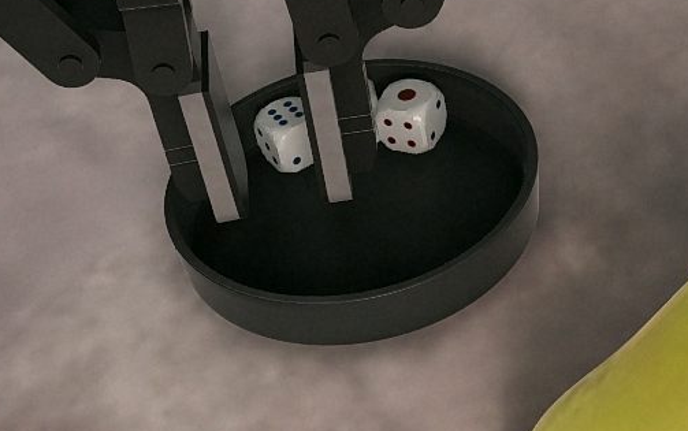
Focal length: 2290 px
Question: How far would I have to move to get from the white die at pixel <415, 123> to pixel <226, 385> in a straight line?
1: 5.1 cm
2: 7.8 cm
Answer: 2

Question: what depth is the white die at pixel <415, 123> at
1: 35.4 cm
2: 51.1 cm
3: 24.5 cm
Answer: 2

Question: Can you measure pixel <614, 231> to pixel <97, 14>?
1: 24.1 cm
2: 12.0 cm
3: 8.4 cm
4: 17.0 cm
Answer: 2

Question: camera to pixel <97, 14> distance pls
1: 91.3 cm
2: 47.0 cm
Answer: 2

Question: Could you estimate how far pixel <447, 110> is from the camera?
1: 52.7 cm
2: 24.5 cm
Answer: 1

